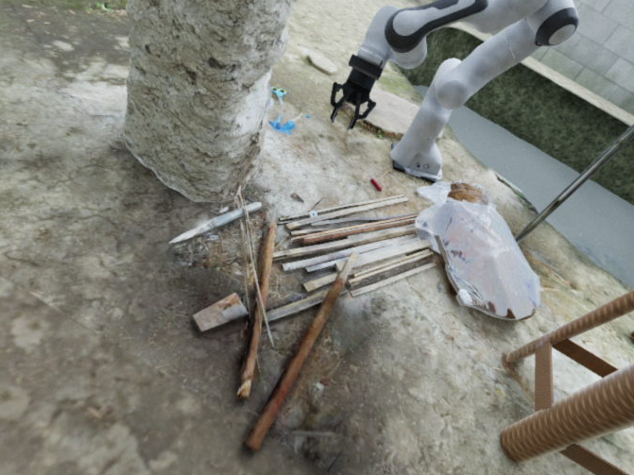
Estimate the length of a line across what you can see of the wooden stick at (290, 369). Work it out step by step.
True span: about 50.6 cm
Edge pixels: (248, 449), (354, 250)
Apparent span = sqrt((354 - 248)^2 + (449 - 250)^2) = 225 px
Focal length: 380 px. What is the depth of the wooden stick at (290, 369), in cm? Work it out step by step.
Depth = focal length * true span / apparent span = 380 * 50.6 / 225 = 85.5 cm
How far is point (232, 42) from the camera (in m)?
0.702
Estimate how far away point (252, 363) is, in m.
0.717
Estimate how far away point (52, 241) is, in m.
0.750
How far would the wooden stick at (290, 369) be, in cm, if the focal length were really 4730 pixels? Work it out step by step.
Depth = focal length * true span / apparent span = 4730 * 50.6 / 225 = 1063.7 cm
